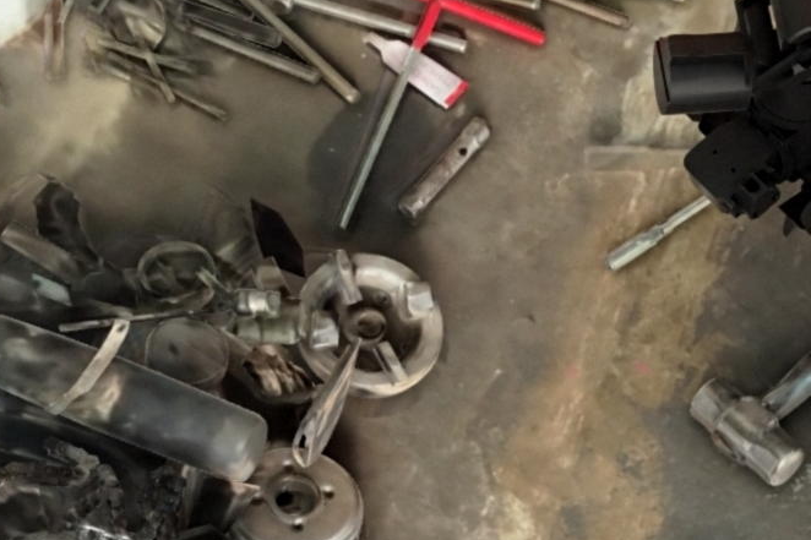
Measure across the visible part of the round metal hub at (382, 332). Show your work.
Real size ~ 11.7 cm
Opposite edges: (301, 290), (435, 360)
Apparent size = sqrt((435 - 301)**2 + (360 - 290)**2) = 151 px
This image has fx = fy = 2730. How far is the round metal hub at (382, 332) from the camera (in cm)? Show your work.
Distance = focal length * real size / apparent size = 2730 * 11.7 / 151 = 211.5 cm
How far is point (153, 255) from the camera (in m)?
2.19
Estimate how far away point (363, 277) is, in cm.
213.8
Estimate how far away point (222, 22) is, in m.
2.33
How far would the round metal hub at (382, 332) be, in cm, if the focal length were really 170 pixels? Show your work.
Distance = focal length * real size / apparent size = 170 * 11.7 / 151 = 13.2 cm
